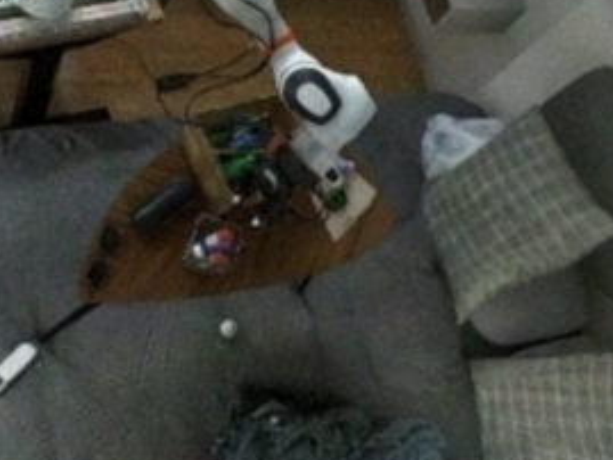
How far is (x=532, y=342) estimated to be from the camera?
8.414ft

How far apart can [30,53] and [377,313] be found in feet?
3.84

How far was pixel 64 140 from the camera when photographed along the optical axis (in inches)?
86.60

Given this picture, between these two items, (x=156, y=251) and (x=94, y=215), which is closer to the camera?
(x=156, y=251)

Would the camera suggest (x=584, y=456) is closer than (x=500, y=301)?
Yes

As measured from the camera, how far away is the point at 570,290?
2553 mm

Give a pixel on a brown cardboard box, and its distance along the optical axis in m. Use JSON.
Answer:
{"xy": [199, 142], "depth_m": 1.714}

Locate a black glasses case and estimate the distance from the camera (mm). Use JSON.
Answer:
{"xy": [144, 222], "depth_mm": 1659}

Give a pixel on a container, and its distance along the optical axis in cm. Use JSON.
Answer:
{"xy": [208, 272], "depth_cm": 172.1}

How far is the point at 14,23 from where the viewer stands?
1878 mm

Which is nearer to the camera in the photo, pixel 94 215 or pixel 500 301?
pixel 94 215

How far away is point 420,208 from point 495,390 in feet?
1.92

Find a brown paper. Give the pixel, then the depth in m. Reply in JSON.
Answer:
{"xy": [336, 224], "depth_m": 1.894}

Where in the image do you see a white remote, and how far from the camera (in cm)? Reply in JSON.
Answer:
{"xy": [26, 358], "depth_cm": 194.6}

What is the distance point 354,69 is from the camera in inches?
129.86

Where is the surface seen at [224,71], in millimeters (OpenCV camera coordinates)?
(-303, -585, 3039)

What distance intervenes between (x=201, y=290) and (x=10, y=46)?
758 mm

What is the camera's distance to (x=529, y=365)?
7.621ft

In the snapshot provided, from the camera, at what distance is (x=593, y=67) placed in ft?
8.22

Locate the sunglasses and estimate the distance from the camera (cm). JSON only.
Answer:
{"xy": [105, 242], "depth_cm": 162.3}

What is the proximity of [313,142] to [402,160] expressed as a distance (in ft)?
3.61

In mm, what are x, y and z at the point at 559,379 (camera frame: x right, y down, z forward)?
(658, 388, 2276)

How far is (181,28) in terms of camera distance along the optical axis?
3031 mm
